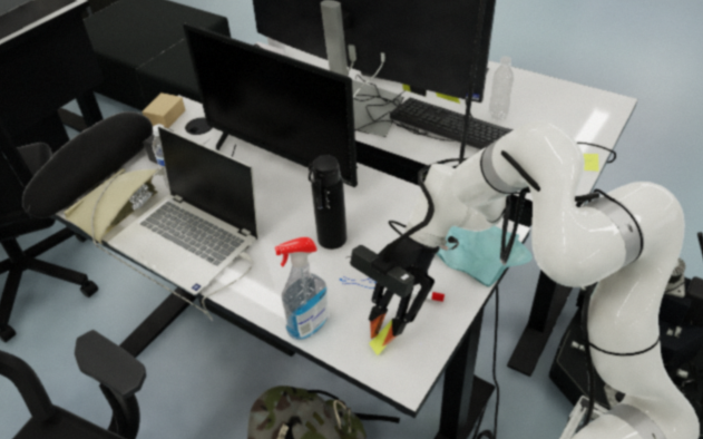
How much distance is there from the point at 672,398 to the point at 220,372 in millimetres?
1641

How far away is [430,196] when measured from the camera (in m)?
1.260

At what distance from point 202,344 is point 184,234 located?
837mm

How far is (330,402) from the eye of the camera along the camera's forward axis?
1961mm

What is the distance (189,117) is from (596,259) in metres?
1.541

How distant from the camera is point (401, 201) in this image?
175.5 cm

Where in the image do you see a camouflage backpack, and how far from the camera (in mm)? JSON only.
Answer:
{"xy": [274, 438], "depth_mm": 1810}

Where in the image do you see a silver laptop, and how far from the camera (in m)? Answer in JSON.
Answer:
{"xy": [214, 186], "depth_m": 1.656}

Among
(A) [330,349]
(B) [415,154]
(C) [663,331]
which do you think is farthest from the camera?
(C) [663,331]

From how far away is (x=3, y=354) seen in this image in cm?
155.8

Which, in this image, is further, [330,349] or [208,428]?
[208,428]

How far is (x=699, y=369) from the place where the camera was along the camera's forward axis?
210.1 centimetres

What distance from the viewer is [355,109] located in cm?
205.0

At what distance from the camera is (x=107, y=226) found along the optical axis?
65.66 inches

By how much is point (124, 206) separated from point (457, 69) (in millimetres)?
983

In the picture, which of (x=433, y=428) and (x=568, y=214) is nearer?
(x=568, y=214)

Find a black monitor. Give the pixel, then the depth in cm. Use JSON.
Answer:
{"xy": [254, 109], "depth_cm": 179.4}

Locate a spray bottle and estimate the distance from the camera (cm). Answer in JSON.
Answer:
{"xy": [310, 301], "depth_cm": 137.0}

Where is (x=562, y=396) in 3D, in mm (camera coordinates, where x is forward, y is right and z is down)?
(2181, 704, 590)

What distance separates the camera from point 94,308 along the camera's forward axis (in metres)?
2.538

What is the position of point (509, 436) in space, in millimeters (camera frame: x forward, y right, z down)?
(2088, 506, 693)
